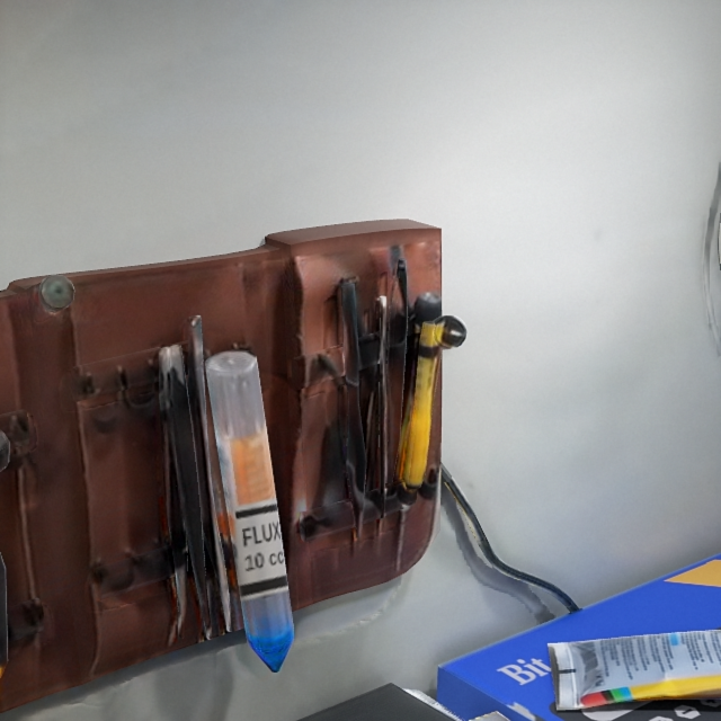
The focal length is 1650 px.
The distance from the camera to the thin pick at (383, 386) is 634 millimetres.
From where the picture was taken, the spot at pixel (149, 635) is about 614 millimetres away.
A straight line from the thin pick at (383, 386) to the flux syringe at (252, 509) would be 76 millimetres long.
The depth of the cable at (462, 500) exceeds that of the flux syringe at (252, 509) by 111 millimetres.
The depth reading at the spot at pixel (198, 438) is 589 millimetres.
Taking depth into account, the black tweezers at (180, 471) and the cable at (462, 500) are 162 millimetres apart.
